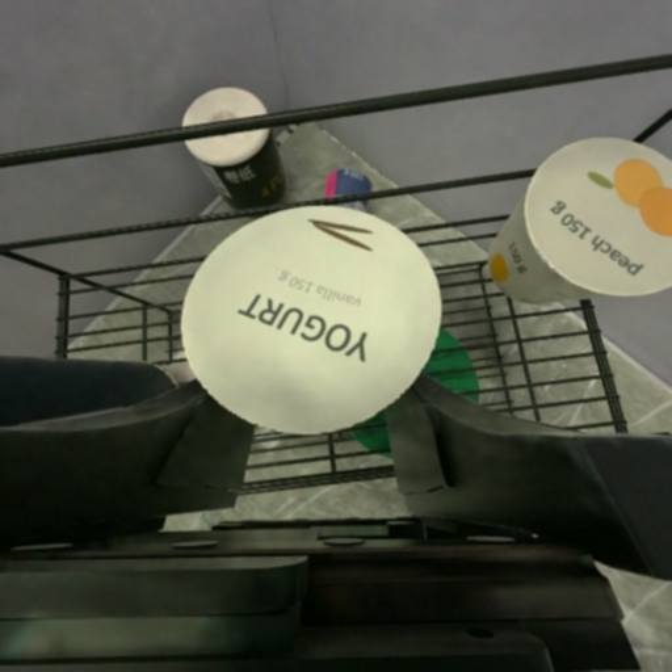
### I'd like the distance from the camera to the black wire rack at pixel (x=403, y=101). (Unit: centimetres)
10.7 cm

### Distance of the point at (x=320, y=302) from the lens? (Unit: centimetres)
9.4 cm

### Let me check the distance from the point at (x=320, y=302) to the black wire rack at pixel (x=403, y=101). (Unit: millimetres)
94 mm

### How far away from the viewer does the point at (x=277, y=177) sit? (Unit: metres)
0.330 m

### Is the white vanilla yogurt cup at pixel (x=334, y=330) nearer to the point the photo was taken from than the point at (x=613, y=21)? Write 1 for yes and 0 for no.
1

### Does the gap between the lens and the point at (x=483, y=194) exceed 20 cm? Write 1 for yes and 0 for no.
1

